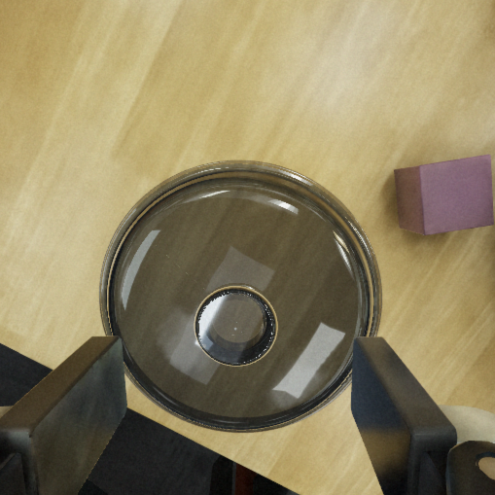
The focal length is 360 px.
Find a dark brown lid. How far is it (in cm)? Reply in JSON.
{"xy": [268, 268], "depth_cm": 14.1}
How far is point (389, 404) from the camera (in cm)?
6.5
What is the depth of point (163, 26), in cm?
14.5
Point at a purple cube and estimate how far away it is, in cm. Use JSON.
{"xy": [464, 199], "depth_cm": 12.9}
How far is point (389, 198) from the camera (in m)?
0.16
